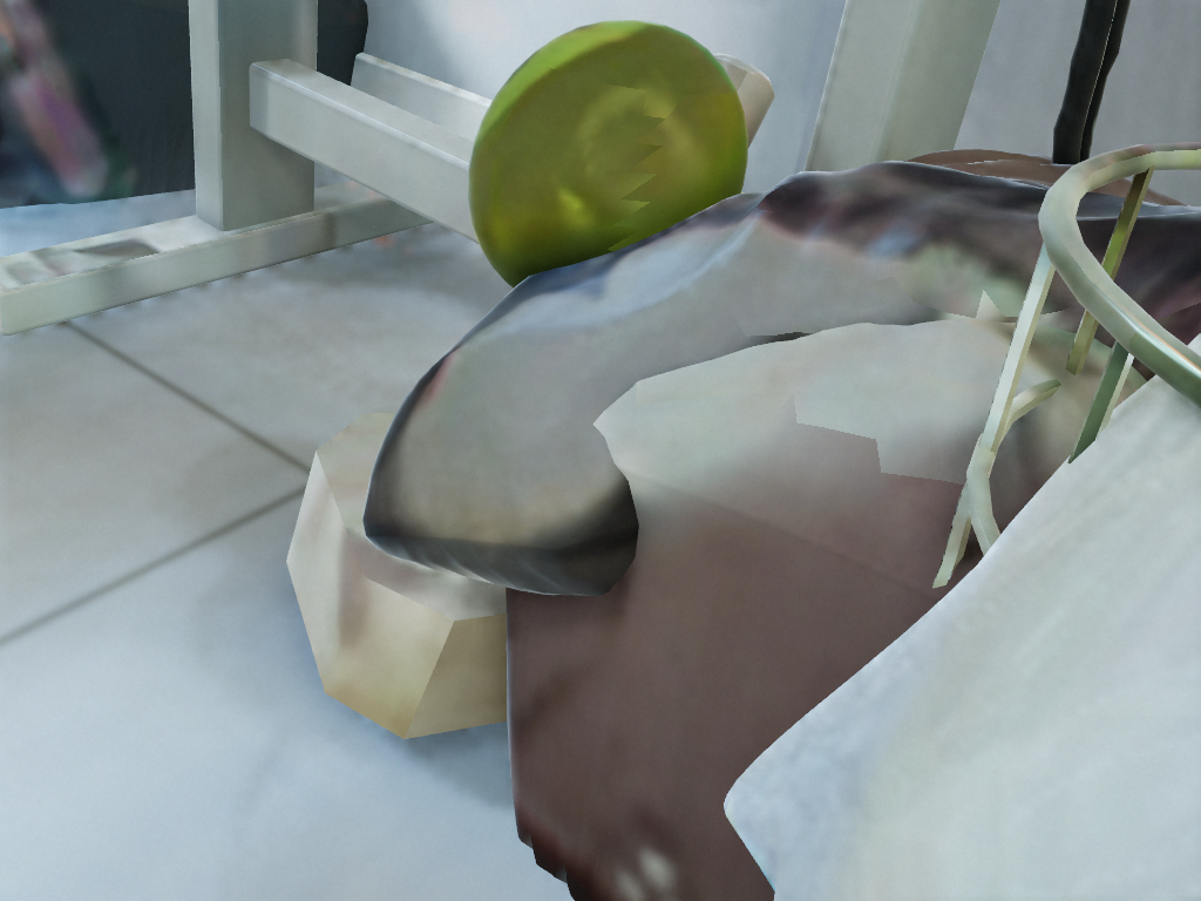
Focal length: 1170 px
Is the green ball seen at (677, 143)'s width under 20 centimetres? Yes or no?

Yes

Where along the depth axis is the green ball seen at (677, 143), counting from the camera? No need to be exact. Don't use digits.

Thirty-one centimetres

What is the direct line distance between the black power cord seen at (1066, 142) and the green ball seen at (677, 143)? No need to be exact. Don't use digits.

Fifteen centimetres

